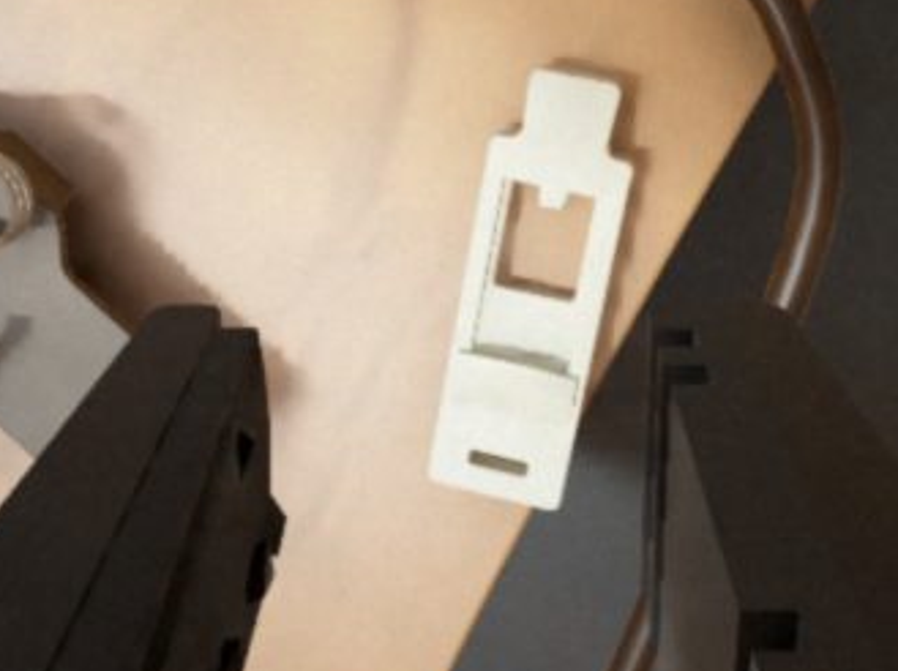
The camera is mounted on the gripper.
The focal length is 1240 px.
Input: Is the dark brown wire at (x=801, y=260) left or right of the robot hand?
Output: Right.
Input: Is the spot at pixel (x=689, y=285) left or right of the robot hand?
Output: Right.
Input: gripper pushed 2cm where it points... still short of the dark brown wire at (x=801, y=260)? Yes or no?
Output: Yes.
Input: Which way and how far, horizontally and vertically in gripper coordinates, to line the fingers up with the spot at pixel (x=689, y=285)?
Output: Right 2.6in; down 4.8in.
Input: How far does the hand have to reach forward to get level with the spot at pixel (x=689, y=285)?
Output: 12.1in.
